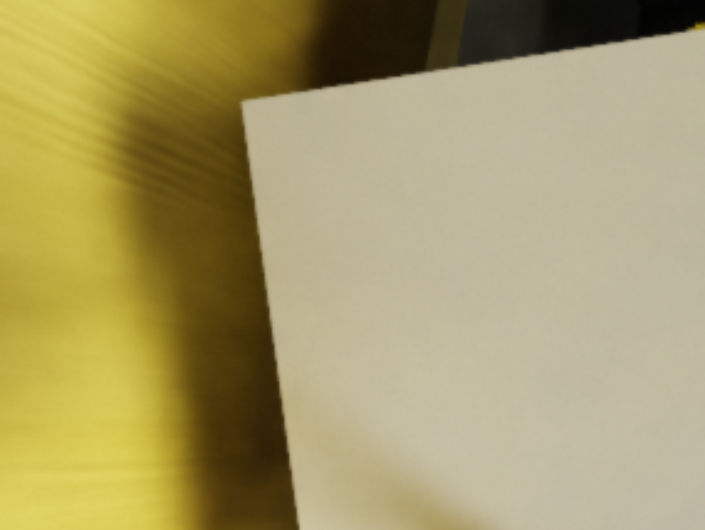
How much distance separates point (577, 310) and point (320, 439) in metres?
0.084

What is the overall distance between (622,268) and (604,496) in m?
0.048

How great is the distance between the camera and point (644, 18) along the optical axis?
0.481m

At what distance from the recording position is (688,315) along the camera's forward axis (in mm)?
97

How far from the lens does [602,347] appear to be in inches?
4.26

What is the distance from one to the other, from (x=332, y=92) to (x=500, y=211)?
4.9 cm

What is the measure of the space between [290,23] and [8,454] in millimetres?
247

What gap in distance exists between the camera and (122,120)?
0.875ft

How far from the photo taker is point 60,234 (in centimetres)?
25.0

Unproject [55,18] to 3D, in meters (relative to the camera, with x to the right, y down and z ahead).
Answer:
(-0.111, -0.095, 0.244)

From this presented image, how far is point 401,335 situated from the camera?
0.139 m

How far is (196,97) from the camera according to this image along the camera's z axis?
29.5cm

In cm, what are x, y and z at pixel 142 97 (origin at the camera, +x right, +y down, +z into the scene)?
(-8.9, -7.3, 27.3)

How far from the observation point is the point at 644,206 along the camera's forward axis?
98 millimetres

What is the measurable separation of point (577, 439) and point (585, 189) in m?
0.051

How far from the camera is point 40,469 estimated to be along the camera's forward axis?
249mm

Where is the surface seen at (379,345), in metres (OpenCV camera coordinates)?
(0.008, 0.019, 0.144)
